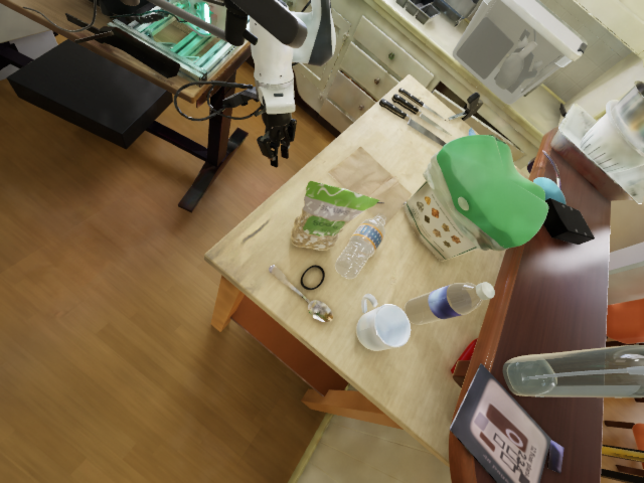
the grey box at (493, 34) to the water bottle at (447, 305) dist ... 125.0 cm.
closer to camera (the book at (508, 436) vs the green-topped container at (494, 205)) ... The book.
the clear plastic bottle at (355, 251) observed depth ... 65.2 cm.
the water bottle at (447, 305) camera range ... 57.7 cm.
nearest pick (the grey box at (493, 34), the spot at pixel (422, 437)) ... The spot at pixel (422, 437).
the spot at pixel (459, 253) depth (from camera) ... 73.6 cm.
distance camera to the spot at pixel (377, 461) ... 87.6 cm.
